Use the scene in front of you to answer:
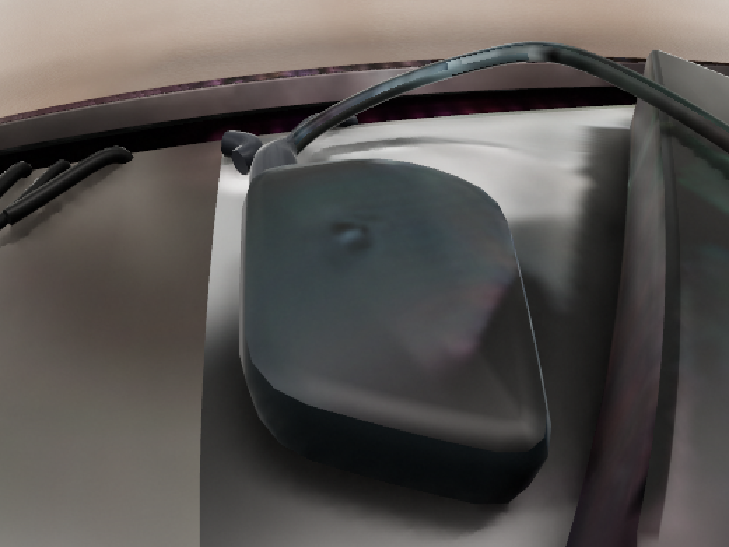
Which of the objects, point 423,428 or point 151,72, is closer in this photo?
point 423,428

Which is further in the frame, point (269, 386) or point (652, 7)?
point (652, 7)

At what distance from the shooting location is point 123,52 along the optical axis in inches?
8.71

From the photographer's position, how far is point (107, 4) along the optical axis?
0.30m

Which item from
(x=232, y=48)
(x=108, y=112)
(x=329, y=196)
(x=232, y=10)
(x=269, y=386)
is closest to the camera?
(x=269, y=386)

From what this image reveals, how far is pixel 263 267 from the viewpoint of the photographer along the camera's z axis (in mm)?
105

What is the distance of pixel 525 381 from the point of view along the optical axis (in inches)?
3.34

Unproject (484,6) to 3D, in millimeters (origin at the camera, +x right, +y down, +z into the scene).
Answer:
(67, -144, 254)

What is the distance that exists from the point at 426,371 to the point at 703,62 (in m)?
0.24

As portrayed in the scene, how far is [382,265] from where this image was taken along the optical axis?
10.4cm

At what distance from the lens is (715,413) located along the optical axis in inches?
2.55

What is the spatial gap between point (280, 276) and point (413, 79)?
10.1 cm

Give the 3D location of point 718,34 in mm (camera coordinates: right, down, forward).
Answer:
(220, -140, 247)

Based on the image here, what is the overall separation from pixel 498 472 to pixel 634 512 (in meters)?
0.03

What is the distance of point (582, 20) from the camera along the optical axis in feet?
0.80

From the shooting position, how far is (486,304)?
96 mm

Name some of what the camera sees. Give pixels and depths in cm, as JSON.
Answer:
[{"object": "grey adapter", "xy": [456, 402], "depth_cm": 8.2}]

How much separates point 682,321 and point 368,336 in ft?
0.18
